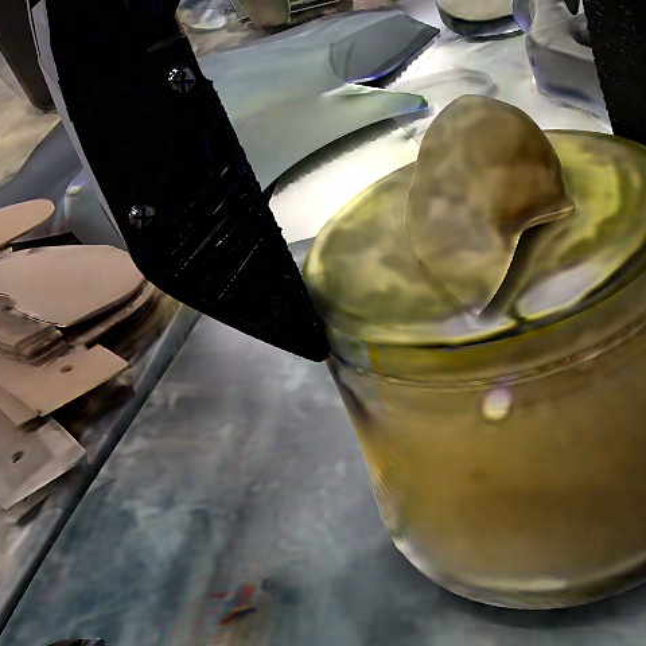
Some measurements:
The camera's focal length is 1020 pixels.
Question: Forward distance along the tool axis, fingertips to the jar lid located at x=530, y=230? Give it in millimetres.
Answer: 51

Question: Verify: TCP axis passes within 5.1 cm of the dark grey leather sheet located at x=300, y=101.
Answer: no

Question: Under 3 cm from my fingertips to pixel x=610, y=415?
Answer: no

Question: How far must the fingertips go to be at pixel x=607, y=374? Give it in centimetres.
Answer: 6

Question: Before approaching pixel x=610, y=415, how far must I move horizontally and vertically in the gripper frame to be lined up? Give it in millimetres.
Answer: right: 42 / up: 25

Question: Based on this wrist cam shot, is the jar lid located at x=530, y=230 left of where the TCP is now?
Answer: no

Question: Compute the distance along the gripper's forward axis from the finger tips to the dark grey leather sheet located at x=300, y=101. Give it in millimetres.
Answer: 417

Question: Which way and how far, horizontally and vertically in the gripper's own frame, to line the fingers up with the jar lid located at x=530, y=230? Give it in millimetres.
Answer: right: 30 / up: 58

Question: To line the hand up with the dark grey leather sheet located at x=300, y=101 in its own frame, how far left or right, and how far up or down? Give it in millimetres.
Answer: left: 27 / up: 79

